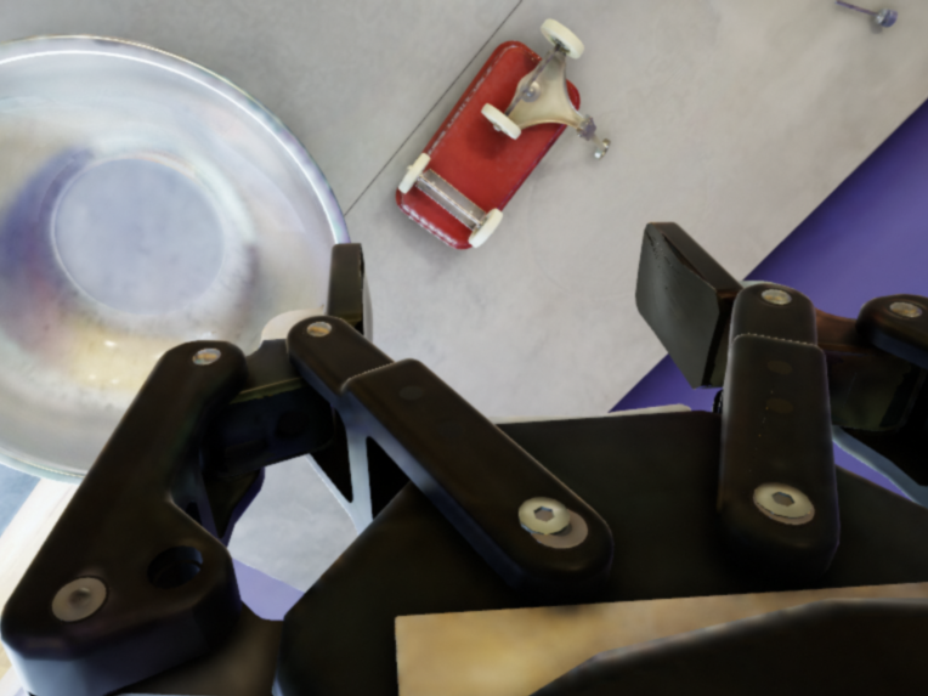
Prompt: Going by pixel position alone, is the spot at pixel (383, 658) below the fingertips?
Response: Yes.

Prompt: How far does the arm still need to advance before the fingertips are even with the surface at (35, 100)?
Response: 0.161 meters.

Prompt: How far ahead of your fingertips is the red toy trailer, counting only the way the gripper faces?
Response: 0.193 meters.

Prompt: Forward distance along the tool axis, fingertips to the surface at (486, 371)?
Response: 0.210 meters.

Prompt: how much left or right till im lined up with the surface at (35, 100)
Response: 0.168 meters left.

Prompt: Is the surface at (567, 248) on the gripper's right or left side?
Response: Right.

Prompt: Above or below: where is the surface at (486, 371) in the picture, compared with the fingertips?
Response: Below.

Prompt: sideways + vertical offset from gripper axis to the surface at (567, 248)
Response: 0.085 meters right; 0.089 meters down.

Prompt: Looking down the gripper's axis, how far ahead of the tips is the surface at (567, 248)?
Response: 0.221 meters.

